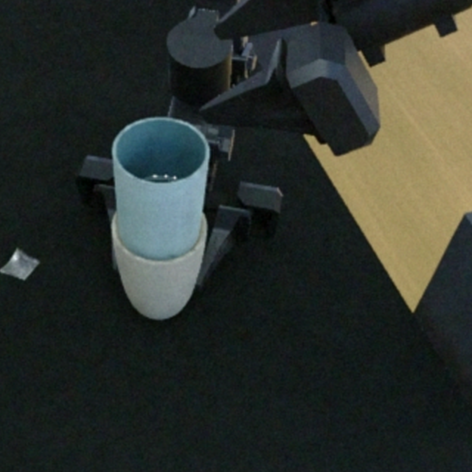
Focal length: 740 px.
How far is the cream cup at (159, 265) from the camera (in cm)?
61.4
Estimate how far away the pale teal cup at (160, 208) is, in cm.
57.8
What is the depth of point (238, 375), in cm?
64.2
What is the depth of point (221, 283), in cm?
70.2
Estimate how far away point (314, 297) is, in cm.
69.4
